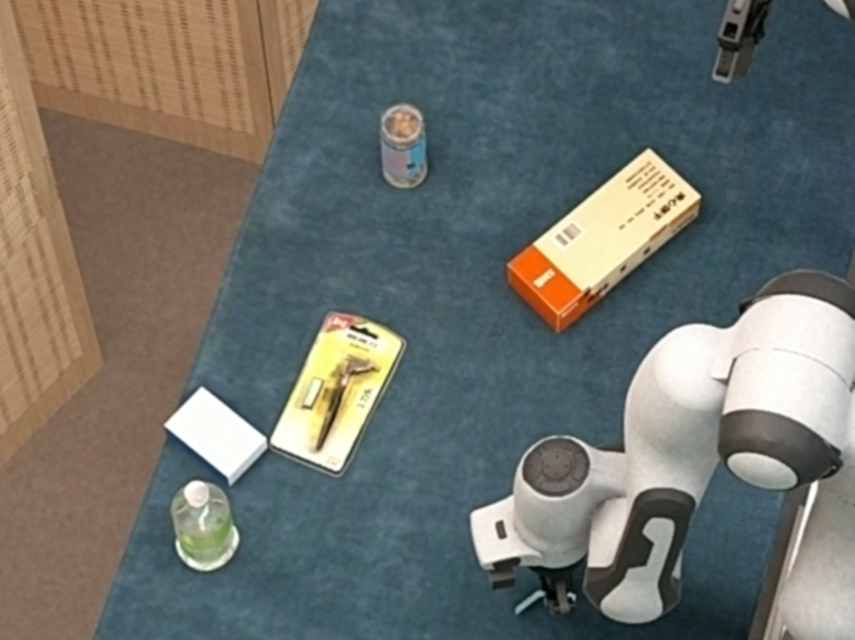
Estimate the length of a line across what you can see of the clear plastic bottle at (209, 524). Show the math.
Real size ≈ 6.5 cm
Endpoints: (176, 535), (231, 517)
Size in the image = √((231 − 176)² + (535 − 517)²) = 58 px
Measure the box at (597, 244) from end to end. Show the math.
Real size ≈ 23.5 cm
Endpoints: (528, 303), (679, 175)
Size in the image = √((679 − 528)² + (303 − 175)²) = 198 px
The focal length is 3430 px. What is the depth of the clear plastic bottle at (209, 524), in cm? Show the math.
Distance = focal length × real size / size in the image = 3430 × 6.5 / 58 = 384.4 cm
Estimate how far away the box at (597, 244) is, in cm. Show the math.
Distance = focal length × real size / size in the image = 3430 × 23.5 / 198 = 407.1 cm
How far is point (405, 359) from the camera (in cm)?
401.5
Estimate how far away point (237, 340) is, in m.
4.04
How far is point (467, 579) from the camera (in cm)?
389.1
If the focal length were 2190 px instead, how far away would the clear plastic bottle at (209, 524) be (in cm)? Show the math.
Distance = focal length × real size / size in the image = 2190 × 6.5 / 58 = 245.4 cm
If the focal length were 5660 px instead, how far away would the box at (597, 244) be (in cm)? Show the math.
Distance = focal length × real size / size in the image = 5660 × 23.5 / 198 = 671.8 cm
